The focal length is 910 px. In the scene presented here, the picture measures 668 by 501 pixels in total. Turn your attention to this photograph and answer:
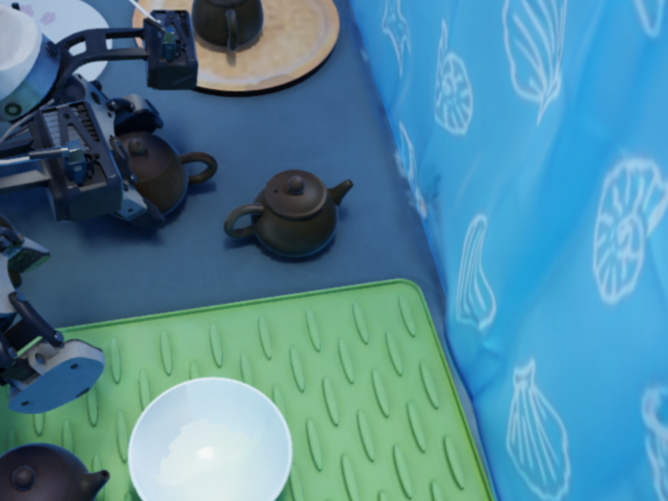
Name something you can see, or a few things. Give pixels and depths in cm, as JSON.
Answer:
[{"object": "white bowl", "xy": [213, 456], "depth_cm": 66.9}, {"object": "brown teapot", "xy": [161, 186], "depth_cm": 76.8}]

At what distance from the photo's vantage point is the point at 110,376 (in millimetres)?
711

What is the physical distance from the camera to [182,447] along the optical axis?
2.183ft

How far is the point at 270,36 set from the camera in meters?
0.969

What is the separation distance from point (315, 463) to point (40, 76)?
0.351 metres

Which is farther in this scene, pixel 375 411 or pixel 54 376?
pixel 375 411

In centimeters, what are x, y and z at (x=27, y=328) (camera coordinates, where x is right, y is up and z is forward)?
(-17.7, -4.6, 51.8)

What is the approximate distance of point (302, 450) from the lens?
68.9 cm

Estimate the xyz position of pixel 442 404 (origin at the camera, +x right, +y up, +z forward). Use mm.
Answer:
(85, -121, 723)

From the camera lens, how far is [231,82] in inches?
35.95

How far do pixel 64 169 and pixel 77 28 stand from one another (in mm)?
526

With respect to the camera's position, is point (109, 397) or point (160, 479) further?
point (109, 397)

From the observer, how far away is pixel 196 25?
0.932 meters

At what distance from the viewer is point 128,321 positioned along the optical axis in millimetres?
738

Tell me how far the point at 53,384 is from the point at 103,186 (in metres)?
0.136

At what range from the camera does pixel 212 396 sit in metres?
0.663

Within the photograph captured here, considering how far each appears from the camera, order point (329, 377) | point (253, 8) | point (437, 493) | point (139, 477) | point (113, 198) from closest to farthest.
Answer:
point (113, 198) < point (139, 477) < point (437, 493) < point (329, 377) < point (253, 8)

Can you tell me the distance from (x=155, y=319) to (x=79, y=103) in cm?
27.2
